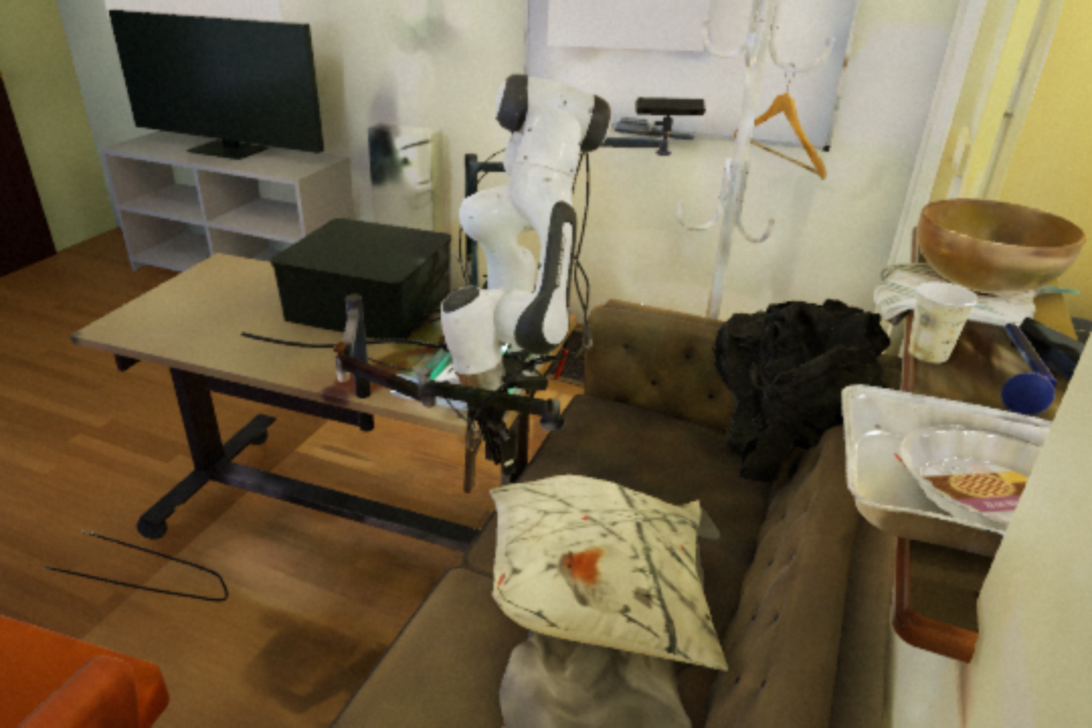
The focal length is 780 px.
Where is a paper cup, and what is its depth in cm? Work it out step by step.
Pixel: (933, 342)
Endpoints: (938, 361), (948, 283)
Span in the image = √((948 - 938)² + (361 - 283)²) = 79 px
Physical span ≈ 13.2 cm
Distance = focal length · physical span / span in the image = 780 · 13.2 / 79 = 130.3 cm
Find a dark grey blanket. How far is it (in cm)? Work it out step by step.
Pixel: (785, 377)
Endpoints: (734, 398), (881, 376)
Span in the image = √((881 - 734)² + (398 - 376)²) = 149 px
Physical span ≈ 35.9 cm
Distance = focal length · physical span / span in the image = 780 · 35.9 / 149 = 187.9 cm
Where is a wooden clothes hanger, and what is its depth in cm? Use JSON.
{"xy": [791, 110], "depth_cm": 193.2}
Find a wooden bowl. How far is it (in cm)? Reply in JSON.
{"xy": [973, 257], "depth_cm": 139.8}
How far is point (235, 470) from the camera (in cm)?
254.1
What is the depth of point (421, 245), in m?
2.110
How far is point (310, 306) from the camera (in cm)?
205.2
